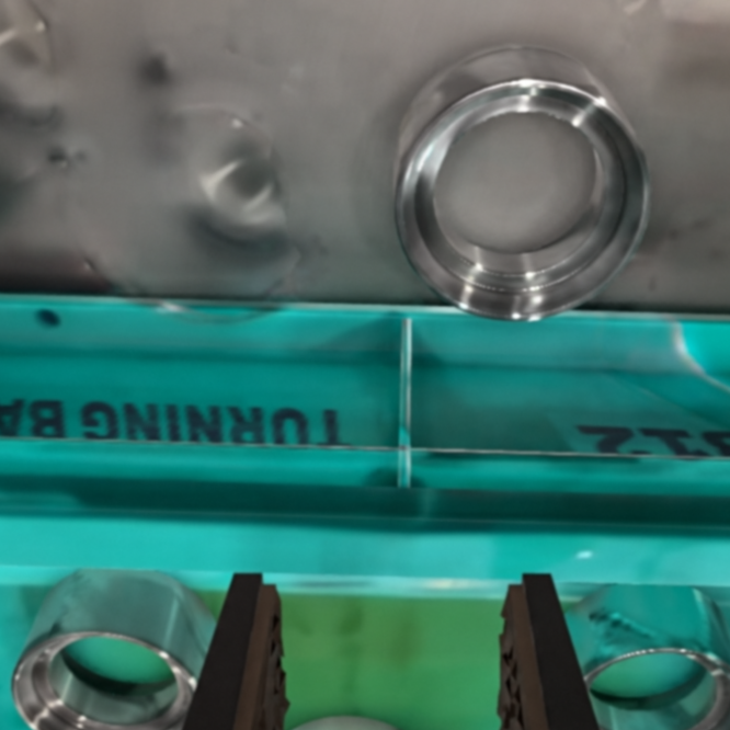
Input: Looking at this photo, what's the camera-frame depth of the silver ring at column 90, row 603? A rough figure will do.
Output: 0.40 metres
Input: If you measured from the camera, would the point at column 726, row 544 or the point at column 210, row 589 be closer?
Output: the point at column 726, row 544
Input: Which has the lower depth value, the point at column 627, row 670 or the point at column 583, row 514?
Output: the point at column 583, row 514
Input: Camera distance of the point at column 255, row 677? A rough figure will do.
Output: 0.13 metres
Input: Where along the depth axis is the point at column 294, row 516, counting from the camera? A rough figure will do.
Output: 0.24 metres
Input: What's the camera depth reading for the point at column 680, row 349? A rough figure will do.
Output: 0.34 metres
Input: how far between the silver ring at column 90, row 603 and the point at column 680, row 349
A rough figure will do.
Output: 0.23 metres
